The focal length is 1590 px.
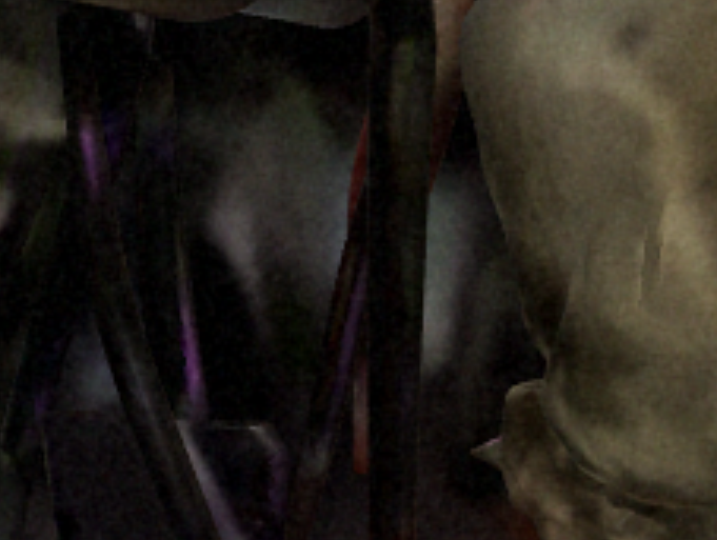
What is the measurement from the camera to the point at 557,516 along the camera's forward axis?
0.399ft

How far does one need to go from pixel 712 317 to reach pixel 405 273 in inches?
1.14

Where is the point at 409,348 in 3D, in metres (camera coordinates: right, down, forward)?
(0.004, 0.006, 0.125)

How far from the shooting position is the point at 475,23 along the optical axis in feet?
0.38

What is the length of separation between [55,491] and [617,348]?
0.06 metres

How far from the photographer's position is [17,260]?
0.13 metres

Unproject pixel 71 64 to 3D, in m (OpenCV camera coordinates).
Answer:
(-0.022, -0.016, 0.124)

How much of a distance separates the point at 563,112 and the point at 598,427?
0.86 inches

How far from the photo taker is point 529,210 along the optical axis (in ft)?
0.38

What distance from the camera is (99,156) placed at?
4.99 inches

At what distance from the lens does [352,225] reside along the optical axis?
12.9 cm

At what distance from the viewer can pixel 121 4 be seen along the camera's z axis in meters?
0.11

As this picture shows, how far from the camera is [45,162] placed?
0.431ft

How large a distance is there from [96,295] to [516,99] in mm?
40

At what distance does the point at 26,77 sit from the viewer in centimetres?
12.8

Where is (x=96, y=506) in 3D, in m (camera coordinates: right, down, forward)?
(-0.023, 0.021, 0.140)
